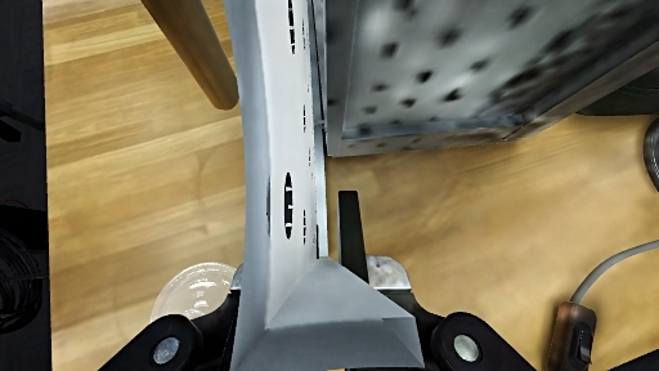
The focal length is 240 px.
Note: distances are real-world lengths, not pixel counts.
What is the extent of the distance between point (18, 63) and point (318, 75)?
1772 millimetres

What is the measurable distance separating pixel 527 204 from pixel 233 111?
32.8 cm

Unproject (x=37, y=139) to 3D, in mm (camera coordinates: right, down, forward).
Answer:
(-1272, -199, 1064)

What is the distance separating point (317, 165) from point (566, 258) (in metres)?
0.26

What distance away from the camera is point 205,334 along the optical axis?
58mm

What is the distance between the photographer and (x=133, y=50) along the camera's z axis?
0.970ft

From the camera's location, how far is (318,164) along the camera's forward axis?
0.833 feet

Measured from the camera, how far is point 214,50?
14.9 cm

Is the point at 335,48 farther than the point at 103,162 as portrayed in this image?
No

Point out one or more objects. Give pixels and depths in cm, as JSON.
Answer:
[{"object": "hammer", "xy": [173, 19], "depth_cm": 11.8}, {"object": "desk lamp cable", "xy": [617, 258], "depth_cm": 22.2}]

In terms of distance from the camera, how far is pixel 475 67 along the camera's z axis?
155 millimetres

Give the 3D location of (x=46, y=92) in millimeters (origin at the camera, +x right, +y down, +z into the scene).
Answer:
(-324, -107, 280)

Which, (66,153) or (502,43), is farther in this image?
(66,153)

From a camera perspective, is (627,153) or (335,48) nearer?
(335,48)

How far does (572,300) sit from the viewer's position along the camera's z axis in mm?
218

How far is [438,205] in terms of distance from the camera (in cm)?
24.9

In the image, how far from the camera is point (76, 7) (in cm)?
31.3

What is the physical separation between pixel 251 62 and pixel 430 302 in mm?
257
